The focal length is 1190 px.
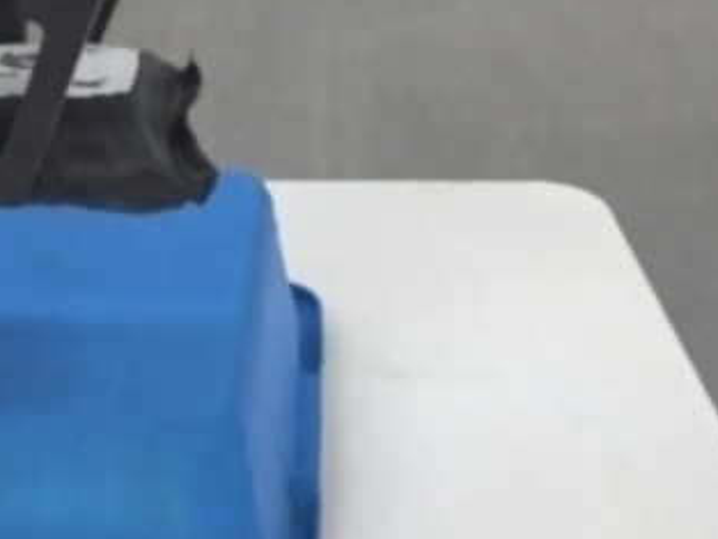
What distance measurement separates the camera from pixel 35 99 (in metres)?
0.310

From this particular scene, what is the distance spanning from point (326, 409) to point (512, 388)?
8.0 cm

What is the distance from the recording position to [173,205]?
1.113ft

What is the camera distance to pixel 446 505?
0.447 metres

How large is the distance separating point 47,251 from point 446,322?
20.1 centimetres

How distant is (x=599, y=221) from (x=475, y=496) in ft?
0.834

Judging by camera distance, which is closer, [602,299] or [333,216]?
[602,299]

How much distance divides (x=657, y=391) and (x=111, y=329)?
0.243m

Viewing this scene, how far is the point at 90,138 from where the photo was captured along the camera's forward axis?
13.16 inches

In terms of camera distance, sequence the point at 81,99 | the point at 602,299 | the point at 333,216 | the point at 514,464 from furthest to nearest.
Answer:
the point at 333,216, the point at 602,299, the point at 514,464, the point at 81,99

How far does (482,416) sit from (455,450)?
0.027 metres

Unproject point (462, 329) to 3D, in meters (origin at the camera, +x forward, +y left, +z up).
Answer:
(0.558, -0.047, -0.027)

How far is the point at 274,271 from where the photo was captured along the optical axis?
48.2 cm

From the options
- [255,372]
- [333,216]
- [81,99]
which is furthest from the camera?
[333,216]

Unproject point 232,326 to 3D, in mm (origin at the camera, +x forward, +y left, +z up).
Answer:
(398, 42, -19)

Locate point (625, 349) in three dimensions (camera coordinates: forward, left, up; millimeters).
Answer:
(545, -118, -35)

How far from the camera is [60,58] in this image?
0.985ft

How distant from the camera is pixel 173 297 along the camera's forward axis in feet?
1.356

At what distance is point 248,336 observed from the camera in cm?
40.5

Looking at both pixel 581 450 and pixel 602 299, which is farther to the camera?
pixel 602 299

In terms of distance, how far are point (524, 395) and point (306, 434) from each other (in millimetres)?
104

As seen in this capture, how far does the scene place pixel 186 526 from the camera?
362mm

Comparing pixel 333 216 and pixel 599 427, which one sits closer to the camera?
pixel 599 427
